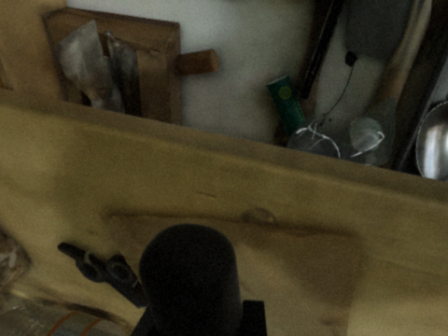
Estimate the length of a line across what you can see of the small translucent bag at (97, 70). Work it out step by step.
Real span ≈ 5.3 cm
Opposite edges: (72, 81), (113, 64)
Span in pixels = sqrt((113 - 72)^2 + (81 - 64)^2) = 44 px
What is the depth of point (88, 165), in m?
0.166
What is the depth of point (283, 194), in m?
0.140
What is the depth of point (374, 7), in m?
0.237
